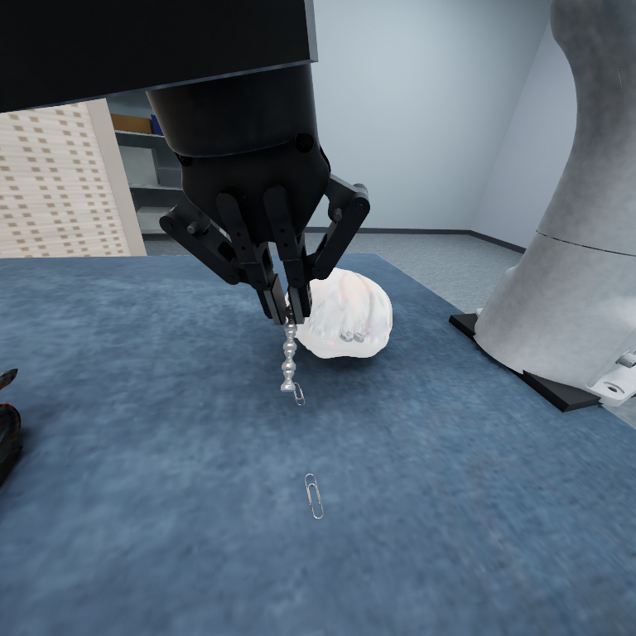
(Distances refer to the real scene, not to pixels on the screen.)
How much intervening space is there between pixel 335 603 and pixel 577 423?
269 mm

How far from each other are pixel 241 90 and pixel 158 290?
0.37 metres

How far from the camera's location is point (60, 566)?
139 millimetres

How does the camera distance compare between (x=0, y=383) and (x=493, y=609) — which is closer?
(x=493, y=609)

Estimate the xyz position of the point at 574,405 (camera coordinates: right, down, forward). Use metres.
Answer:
(0.252, 0.086, 0.262)

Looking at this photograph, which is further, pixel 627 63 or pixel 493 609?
pixel 627 63

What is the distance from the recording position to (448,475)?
199 millimetres

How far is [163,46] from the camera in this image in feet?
0.20

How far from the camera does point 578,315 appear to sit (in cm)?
26.3

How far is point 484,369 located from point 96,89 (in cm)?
36.8

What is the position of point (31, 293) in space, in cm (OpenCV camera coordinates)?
(-38.9, -3.3, 36.1)

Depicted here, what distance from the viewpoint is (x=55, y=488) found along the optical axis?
16.9 centimetres

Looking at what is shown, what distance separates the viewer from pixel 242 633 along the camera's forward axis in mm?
125

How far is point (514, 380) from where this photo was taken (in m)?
0.30

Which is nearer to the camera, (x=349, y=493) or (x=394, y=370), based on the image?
(x=349, y=493)

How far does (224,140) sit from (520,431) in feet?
1.02

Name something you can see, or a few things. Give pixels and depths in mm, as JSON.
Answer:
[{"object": "beaded rod", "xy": [290, 332], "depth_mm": 213}]

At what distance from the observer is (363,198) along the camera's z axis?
14.3cm
